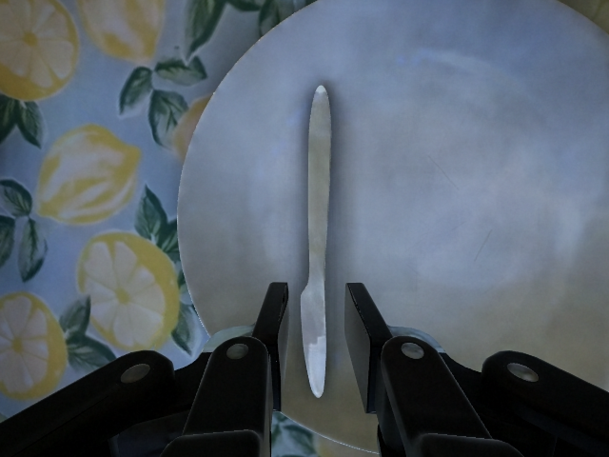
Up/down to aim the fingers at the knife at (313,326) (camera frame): down
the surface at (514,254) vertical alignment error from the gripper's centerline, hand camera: up by 0.012 metres
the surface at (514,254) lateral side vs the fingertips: right
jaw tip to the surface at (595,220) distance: 0.132 metres
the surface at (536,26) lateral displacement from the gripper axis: right by 0.094 metres
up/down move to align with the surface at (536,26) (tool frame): up by 0.112 metres
